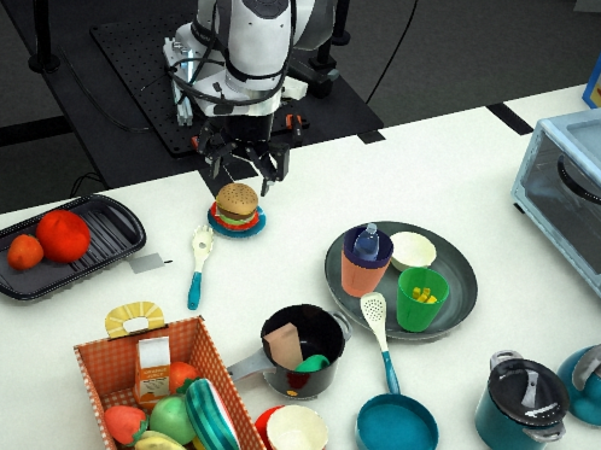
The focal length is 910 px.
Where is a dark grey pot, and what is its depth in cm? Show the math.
Position in the image: (311, 325)
Edge pixels: (278, 392), (300, 304)
Apparent span = √((300 − 278)² + (392 − 304)²) = 91 px
Physical span ≈ 12.7 cm
Distance from the camera = focal length × physical span / apparent span = 910 × 12.7 / 91 = 127.0 cm
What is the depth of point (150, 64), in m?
1.90
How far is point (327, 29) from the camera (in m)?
1.37
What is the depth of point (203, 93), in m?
1.31
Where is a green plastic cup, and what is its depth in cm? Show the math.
Position in the image: (410, 315)
Edge pixels: (422, 268), (422, 330)
Apparent span = 330 − 268 = 62 px
Physical span ≈ 9.5 cm
Distance from the camera = focal length × physical span / apparent span = 910 × 9.5 / 62 = 139.4 cm
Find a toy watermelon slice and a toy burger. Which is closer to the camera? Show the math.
Toy watermelon slice: pixel (221, 428), depth ≈ 111.8 cm
Toy burger: pixel (239, 208), depth ≈ 147.8 cm
Compare the depths: 111.8 < 147.8
Closer to the camera: toy watermelon slice
